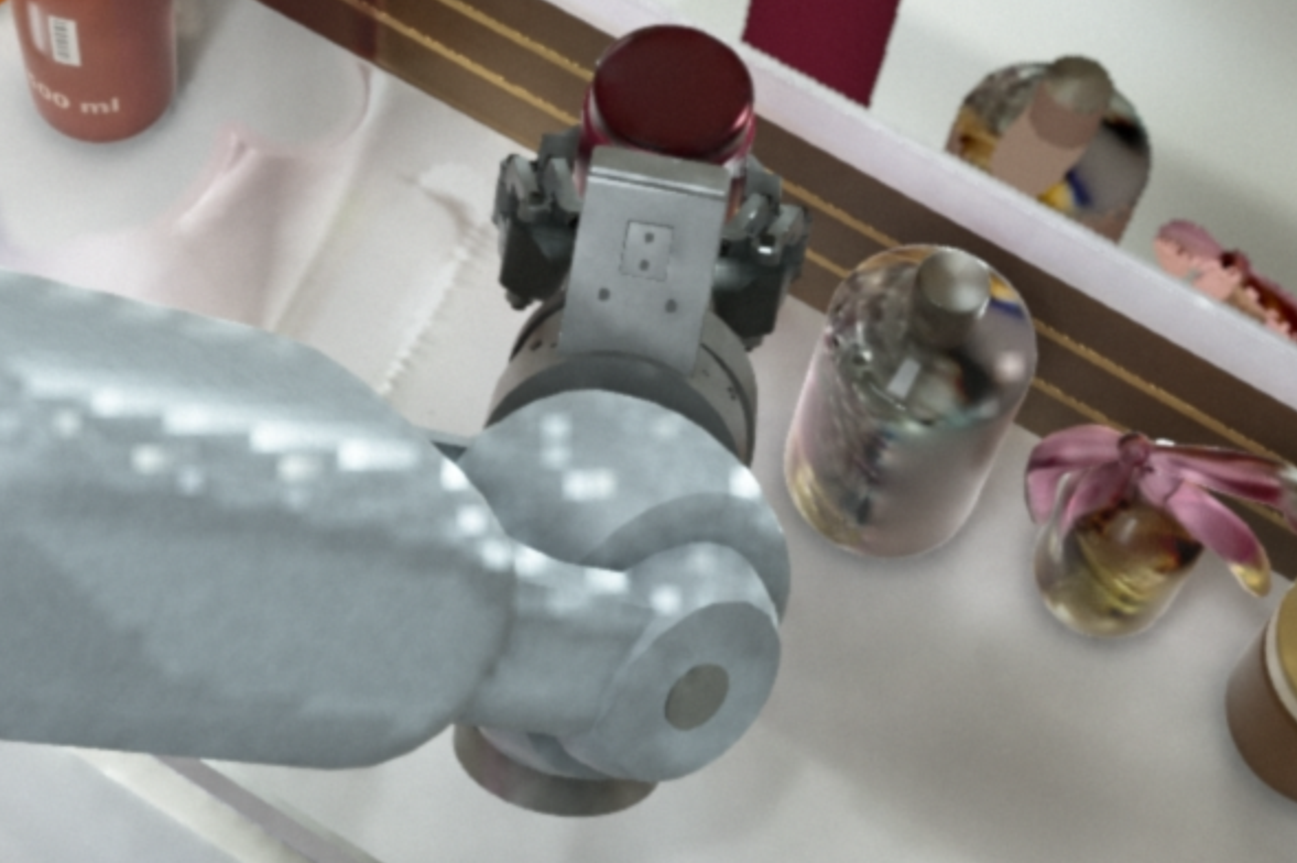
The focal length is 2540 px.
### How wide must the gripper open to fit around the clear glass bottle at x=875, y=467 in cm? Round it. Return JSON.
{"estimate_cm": 8}

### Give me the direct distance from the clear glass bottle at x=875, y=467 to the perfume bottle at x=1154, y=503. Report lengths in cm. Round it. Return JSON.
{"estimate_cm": 11}

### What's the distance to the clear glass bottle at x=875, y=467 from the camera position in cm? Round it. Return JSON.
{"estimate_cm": 97}

